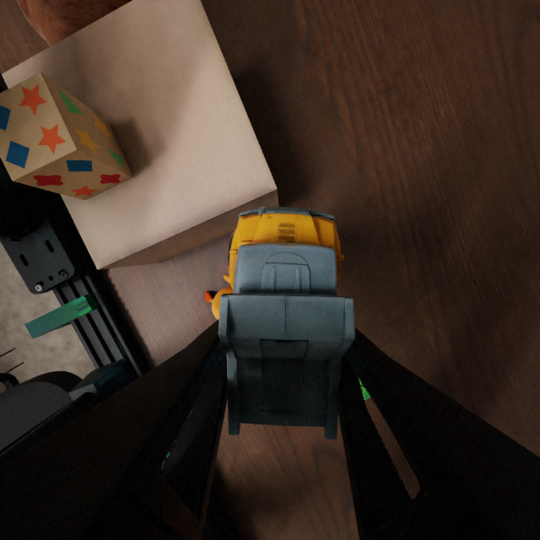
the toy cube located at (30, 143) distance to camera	12.5 cm
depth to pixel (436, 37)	24.2 cm
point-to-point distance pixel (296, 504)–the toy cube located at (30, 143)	52.3 cm
